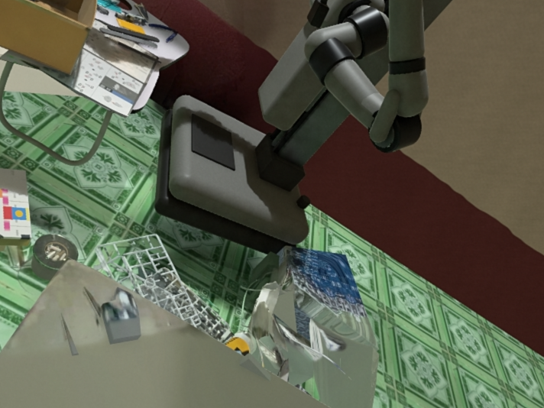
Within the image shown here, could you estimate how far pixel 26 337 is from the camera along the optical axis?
54.3cm

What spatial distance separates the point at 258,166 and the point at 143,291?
61.4 cm

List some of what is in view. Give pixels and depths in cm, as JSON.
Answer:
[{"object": "open brown cardboard box", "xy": [59, 29], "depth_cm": 89.8}, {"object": "grey packaging", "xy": [276, 306], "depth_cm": 122.9}, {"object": "white instruction sheet", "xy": [116, 75], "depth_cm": 108.6}]

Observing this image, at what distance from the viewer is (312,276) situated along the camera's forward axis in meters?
1.26

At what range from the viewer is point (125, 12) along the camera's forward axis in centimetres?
131.3

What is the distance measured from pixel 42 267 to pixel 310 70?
80.3 cm

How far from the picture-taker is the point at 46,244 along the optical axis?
0.94 metres

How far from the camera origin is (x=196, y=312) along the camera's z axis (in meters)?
0.99

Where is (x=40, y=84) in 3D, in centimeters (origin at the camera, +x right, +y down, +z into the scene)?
(-70.6, -36.5, 132.5)

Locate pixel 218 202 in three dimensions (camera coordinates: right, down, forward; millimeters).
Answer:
(-150, -5, 1246)

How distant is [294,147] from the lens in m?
1.38

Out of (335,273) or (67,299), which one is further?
(335,273)

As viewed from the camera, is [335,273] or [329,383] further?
[335,273]

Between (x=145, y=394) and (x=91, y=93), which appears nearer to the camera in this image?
(x=145, y=394)

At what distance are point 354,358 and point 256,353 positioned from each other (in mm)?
246

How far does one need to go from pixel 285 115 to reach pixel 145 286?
61.2cm

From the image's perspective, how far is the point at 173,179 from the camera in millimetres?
1205

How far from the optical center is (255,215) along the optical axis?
1.30 m
